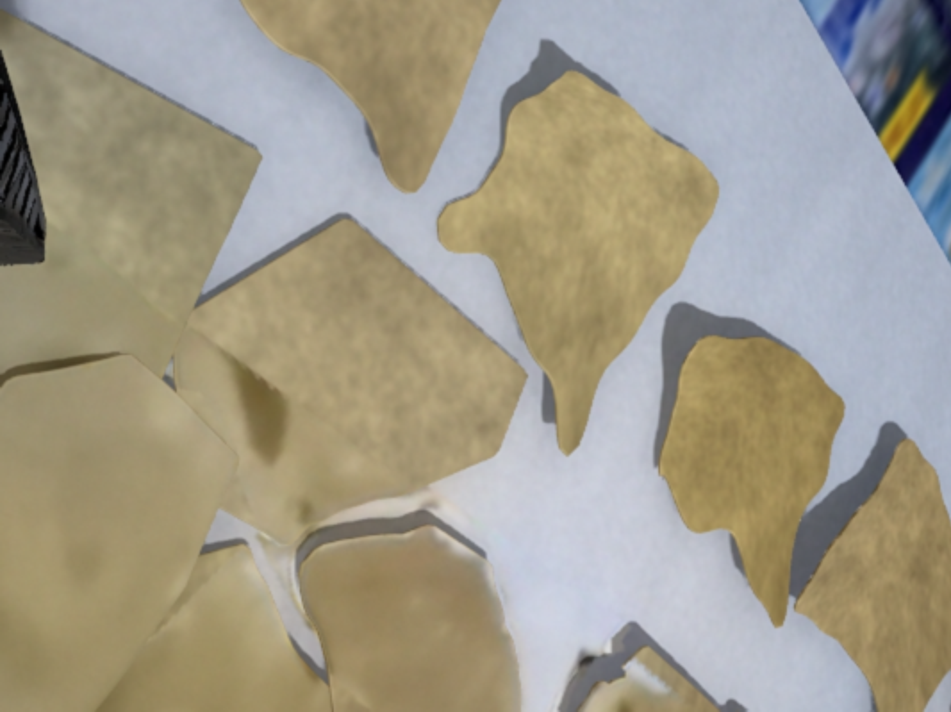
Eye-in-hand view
Q1. Looking at this photo, what's the depth of the thin tan chip seen at 901,618? I need it in metres. Number only.
A1. 0.461

Q2. From the wrist camera, does the thin tan chip seen at 901,618 show up left or right of the gripper?
A2. right

Q3. my fingertips and pixel 165,493, less than 0.16 m apart?
A3. yes

Q4. How far past the fingertips, in the pointing direction, is pixel 784,509? I need it in metres. Number only.
A4. 0.233

Q5. Along the approach axis only, how far from the fingertips to pixel 239,282? I need it in metres. Number only.
A5. 0.100

